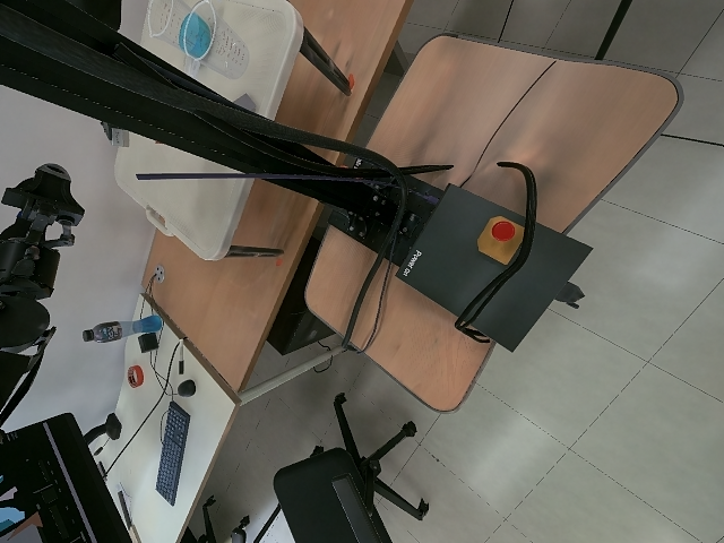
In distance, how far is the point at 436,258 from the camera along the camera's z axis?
1.693 feet

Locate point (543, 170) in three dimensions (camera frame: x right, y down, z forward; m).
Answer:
(0.335, -0.187, 0.500)

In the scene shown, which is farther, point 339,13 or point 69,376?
point 69,376

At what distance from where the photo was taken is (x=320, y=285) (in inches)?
28.82

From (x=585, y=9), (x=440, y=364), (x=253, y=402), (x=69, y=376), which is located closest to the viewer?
(x=440, y=364)

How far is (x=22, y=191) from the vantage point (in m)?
0.295

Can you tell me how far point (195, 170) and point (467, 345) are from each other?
0.729 metres

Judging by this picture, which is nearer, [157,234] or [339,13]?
[339,13]

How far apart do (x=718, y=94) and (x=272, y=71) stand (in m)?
1.424

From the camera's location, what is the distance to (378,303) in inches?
25.86

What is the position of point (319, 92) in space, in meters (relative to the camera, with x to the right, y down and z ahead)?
(-0.115, -0.485, 0.731)

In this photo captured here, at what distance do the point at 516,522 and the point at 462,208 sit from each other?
4.962ft

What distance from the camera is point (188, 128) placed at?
0.244m

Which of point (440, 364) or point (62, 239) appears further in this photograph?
point (440, 364)

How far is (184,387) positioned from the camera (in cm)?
98.6

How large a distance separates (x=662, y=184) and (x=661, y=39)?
20.19 inches

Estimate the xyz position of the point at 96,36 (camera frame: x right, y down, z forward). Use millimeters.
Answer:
(-173, -153, 176)

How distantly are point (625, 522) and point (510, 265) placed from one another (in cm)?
136.7

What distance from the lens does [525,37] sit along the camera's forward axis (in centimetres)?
113.9

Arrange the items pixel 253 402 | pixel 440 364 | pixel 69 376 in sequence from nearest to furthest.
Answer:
pixel 440 364 < pixel 69 376 < pixel 253 402

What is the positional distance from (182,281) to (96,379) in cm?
76.7

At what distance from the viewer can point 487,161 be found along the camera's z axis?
54.2 cm

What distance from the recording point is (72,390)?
47.81 inches
